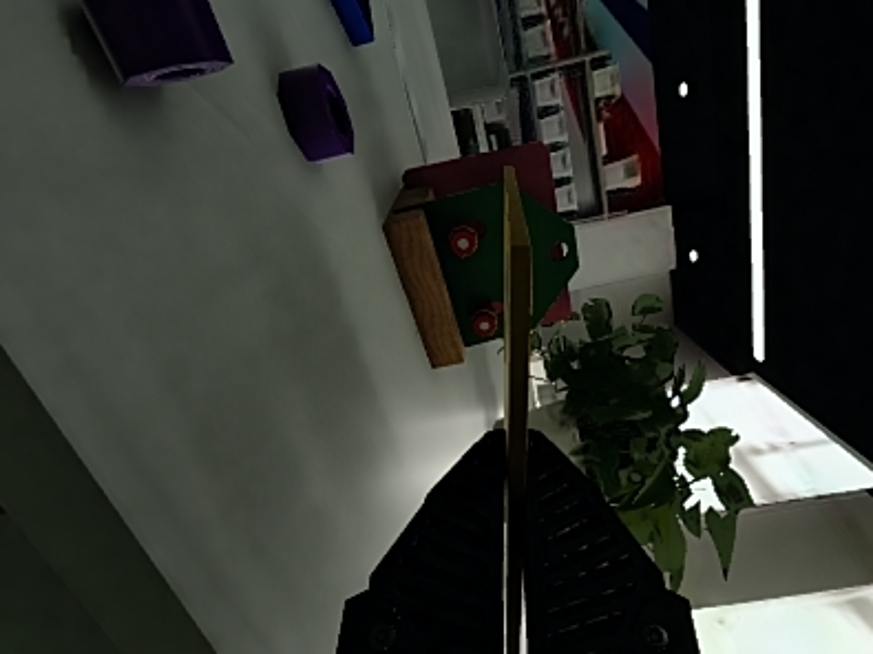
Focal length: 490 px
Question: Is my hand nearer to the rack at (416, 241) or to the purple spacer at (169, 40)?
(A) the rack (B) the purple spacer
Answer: (B)

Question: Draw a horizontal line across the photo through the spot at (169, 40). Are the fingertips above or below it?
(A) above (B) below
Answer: (B)

